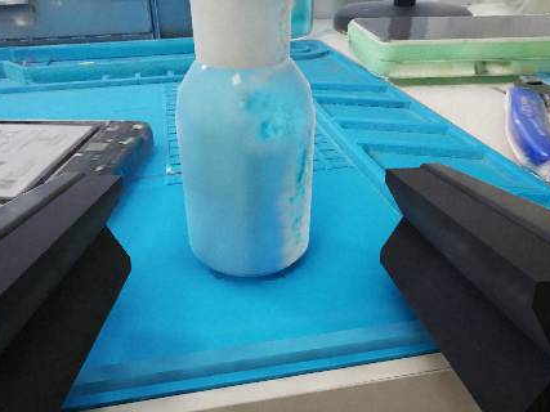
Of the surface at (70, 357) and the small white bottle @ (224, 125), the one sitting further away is the small white bottle @ (224, 125).
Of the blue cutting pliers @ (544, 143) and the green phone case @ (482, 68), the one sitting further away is the green phone case.
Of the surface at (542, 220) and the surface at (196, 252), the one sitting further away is the surface at (196, 252).
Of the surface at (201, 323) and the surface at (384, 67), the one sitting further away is the surface at (384, 67).
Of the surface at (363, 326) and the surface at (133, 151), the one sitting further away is the surface at (133, 151).
